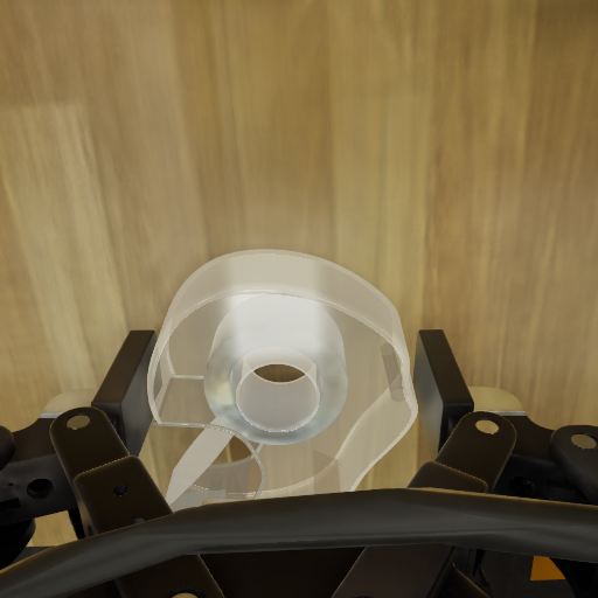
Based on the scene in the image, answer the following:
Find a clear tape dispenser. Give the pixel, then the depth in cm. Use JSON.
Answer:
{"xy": [339, 336], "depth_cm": 15.1}

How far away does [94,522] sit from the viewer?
9.8cm

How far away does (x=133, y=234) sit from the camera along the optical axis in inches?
7.08

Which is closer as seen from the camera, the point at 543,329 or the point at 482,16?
the point at 482,16

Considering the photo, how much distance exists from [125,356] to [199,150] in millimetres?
61

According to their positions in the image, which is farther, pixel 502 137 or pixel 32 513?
pixel 502 137

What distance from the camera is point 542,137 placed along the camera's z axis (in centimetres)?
16.7

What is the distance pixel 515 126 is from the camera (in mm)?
166

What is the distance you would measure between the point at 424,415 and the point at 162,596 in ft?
0.30

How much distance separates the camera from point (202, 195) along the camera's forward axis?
17.5 centimetres

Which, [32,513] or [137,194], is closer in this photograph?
[32,513]

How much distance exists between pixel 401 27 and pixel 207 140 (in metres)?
0.06

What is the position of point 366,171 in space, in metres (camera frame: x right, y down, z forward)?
(0.019, -0.036, 0.171)

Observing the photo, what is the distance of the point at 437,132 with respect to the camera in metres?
0.17

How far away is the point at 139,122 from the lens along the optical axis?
16.6cm

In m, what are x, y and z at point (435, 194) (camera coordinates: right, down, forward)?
(0.039, -0.030, 0.174)

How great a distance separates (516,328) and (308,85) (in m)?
0.10

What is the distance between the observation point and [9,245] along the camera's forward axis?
0.18m
